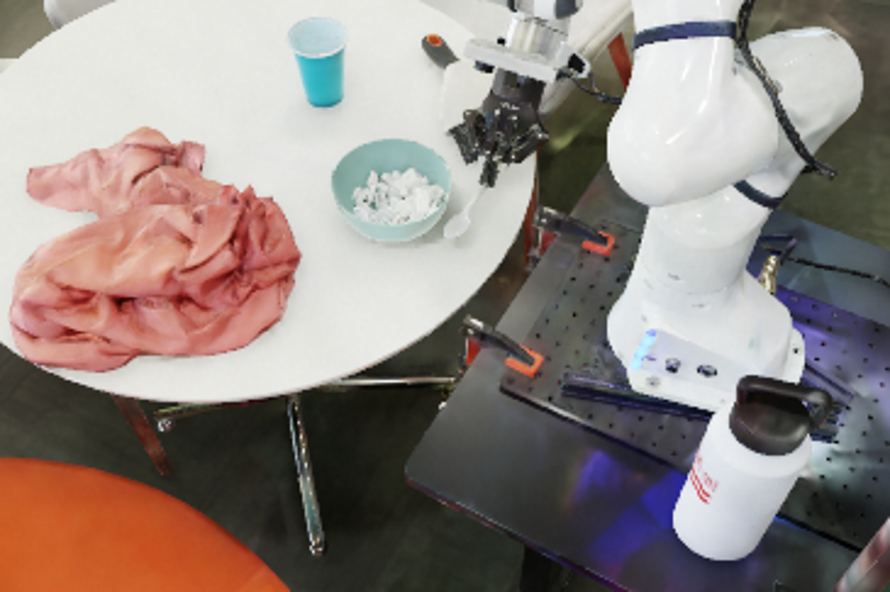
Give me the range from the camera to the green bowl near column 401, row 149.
Roughly 5.0 feet.
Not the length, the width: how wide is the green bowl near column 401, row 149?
Approximately 0.6 feet.
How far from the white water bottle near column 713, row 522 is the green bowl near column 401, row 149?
I get 2.4 feet.
